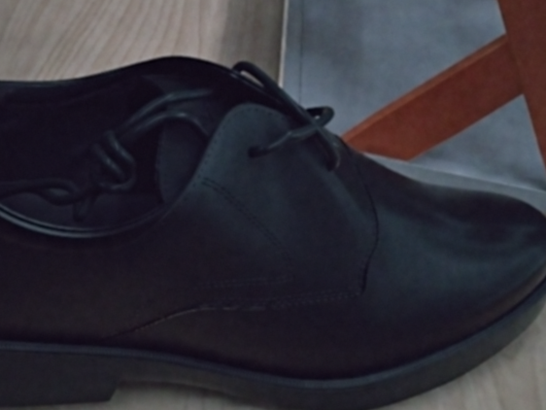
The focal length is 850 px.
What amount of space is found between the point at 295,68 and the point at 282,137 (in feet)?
0.73

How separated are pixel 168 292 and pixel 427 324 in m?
0.11

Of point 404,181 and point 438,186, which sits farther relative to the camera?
point 438,186

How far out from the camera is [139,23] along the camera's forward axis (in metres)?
0.52

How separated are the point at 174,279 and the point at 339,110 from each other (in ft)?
0.74

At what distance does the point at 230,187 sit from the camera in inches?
10.61

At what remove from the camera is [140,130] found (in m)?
0.27

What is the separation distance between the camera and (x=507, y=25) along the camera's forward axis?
0.39 meters

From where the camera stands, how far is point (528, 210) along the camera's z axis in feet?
1.23

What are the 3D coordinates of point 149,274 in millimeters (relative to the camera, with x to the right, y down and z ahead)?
(-39, 22, 263)

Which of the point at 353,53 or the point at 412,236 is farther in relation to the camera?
the point at 353,53

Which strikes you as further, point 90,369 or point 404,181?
point 404,181

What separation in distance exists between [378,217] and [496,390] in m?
0.10

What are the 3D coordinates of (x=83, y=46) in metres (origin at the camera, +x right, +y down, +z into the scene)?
(-0.111, -0.093, 0.482)

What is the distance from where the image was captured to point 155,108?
10.69 inches

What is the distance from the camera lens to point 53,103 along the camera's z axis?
11.82 inches

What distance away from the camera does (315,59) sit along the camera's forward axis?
50.5cm

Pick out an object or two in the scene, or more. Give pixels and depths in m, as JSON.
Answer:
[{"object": "black leather shoe", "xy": [399, 299], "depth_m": 0.319}]
